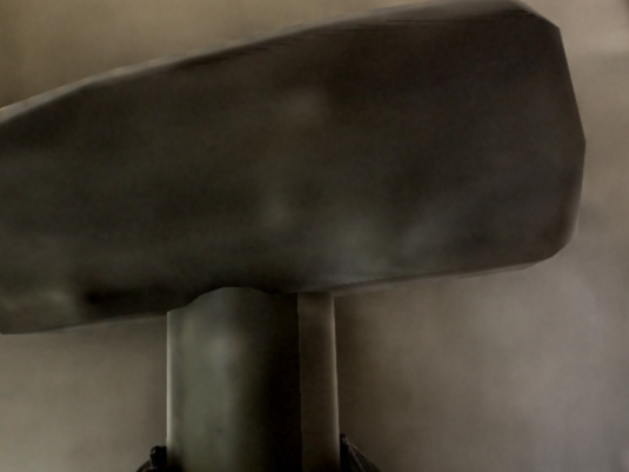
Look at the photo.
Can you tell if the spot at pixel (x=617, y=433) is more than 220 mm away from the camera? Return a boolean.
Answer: False
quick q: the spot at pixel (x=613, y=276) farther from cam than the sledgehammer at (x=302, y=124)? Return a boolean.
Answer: True
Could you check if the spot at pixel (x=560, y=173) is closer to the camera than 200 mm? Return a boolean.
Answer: True
